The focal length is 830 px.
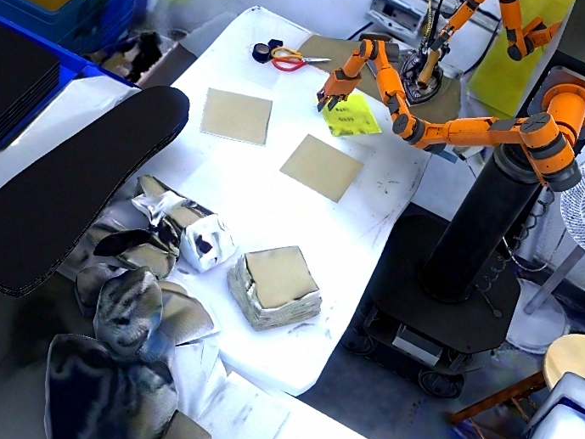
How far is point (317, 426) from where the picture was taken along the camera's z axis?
6.368 ft

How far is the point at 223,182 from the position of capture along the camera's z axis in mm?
2290

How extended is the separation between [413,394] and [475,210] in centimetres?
82.9

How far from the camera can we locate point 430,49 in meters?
2.687

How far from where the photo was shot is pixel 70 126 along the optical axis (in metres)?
2.257

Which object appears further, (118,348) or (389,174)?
(389,174)

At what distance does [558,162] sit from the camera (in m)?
1.765

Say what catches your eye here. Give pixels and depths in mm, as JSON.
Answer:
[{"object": "beige fan-shaped sheet", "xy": [177, 306], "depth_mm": 1975}, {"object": "wooden stool", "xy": [569, 357], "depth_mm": 2516}]

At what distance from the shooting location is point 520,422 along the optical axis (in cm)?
295.5

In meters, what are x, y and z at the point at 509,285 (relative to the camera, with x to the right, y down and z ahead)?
(0.730, 0.223, 2.808)

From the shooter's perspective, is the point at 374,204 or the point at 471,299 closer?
the point at 374,204

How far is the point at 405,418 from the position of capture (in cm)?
285.9

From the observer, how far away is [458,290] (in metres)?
2.673

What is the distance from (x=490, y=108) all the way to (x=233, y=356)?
1573 millimetres

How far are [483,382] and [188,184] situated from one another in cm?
142.0

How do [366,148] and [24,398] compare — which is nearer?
[24,398]

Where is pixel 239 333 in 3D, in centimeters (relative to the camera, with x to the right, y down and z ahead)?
(-12.7, 27.5, 200.4)

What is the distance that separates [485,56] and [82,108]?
56.34 inches
